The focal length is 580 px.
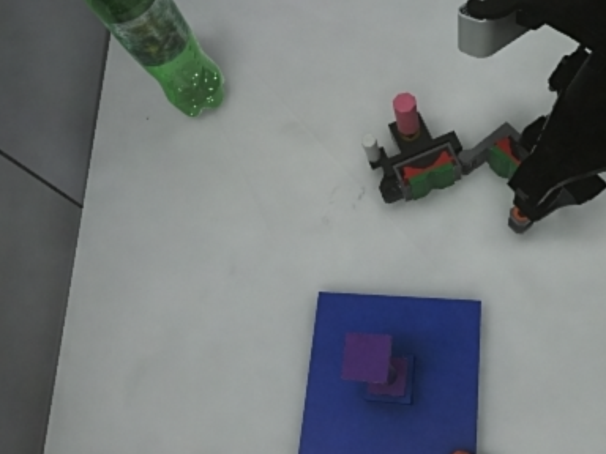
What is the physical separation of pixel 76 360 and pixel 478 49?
0.476 m

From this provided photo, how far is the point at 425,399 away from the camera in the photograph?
47.0cm

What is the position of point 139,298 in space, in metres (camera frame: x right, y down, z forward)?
(-0.159, 0.071, 0.591)

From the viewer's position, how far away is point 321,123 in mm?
608

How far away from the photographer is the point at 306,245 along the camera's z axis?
1.847ft

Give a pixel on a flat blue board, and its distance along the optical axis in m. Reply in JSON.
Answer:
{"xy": [448, 393], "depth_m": 0.467}

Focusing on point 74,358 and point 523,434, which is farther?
point 74,358

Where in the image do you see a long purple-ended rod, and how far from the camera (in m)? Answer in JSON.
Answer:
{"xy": [357, 358], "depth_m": 0.369}

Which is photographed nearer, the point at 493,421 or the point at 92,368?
the point at 493,421

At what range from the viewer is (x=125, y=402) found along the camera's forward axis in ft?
1.821

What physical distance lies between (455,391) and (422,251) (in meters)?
0.131

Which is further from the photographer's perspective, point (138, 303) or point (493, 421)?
point (138, 303)

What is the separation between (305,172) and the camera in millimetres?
592

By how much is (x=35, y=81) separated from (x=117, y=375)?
0.977ft

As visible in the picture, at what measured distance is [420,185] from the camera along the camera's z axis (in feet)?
1.706

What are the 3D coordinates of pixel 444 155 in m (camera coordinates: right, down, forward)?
(0.128, -0.065, 0.515)

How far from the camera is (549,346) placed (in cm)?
46.9

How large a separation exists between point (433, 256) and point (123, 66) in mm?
430

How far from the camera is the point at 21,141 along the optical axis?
1.876 ft

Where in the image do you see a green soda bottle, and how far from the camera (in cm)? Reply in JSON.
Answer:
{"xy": [158, 24], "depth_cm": 52.5}
